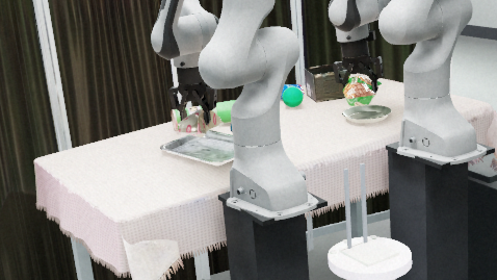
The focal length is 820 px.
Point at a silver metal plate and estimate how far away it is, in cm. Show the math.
Pixel: (350, 115)
Edges: (342, 113), (389, 113)
Span in pixels = 389 - 342 = 47 px
Physical span ≈ 13.6 cm
Depth = focal length × physical span / span in pixels = 820 × 13.6 / 47 = 237.3 cm
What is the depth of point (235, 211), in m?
1.924
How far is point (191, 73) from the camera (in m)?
2.170
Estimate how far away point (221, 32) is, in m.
1.755
